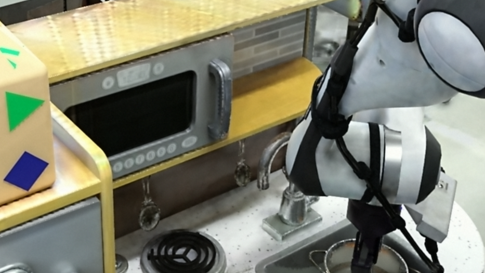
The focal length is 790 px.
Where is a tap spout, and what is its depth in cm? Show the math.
Pixel: (274, 147)
Endpoints: (257, 188), (281, 133)
Span in pixels = sqrt((281 - 257)**2 + (188 - 133)**2) = 60 px
Real span ~ 9.2 cm
Depth = focal length * real span / span in pixels = 790 * 9.2 / 60 = 121.1 cm
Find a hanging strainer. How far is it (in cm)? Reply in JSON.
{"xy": [153, 216], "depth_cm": 122.1}
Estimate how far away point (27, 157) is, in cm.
63.4
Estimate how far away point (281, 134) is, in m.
1.203
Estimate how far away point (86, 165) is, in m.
0.695
